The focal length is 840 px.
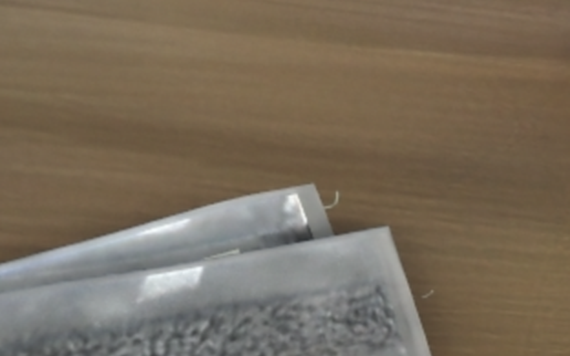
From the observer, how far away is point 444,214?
24.4 cm

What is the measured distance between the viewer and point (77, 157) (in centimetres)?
22.2

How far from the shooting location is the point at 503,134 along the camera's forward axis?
0.26 m

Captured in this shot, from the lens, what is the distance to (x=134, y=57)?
9.28 inches

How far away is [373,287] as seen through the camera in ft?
0.69

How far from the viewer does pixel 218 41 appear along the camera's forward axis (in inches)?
9.60

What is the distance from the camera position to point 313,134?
0.793 ft

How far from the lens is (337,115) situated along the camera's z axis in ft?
0.81

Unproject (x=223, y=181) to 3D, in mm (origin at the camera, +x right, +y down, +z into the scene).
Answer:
(-17, 1, 231)

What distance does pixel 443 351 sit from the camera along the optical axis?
23.1cm

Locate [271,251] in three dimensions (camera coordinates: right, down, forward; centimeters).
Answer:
(-0.4, 1.8, 20.7)
